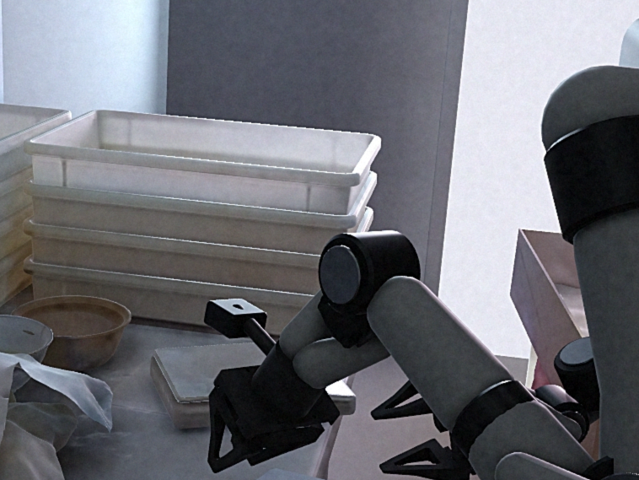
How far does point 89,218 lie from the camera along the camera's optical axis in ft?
4.954

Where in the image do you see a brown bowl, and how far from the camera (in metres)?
(94, 353), 1.370 metres

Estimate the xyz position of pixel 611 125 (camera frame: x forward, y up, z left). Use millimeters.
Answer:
(720, 74, -188)

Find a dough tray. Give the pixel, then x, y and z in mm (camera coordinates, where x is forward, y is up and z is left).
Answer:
(164, 259), at (1507, -27, 212)

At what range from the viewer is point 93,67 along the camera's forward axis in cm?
279.6

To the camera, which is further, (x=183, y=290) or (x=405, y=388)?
(x=183, y=290)

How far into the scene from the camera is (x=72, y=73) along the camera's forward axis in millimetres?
2655

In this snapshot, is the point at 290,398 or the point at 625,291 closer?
the point at 625,291

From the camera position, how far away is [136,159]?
1462 millimetres

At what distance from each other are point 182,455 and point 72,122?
0.654 m

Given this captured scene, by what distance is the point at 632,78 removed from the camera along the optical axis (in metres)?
0.739

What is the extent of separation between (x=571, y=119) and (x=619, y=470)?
0.227 meters

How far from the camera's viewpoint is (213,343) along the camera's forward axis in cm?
150.5

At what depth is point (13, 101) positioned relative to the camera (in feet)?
7.613

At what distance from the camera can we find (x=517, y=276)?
8.530ft

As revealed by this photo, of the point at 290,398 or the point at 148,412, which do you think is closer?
the point at 290,398

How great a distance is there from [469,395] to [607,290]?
0.126 meters

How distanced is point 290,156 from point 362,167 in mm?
264

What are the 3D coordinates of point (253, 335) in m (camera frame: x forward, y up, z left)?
(0.970, -0.084, 0.058)
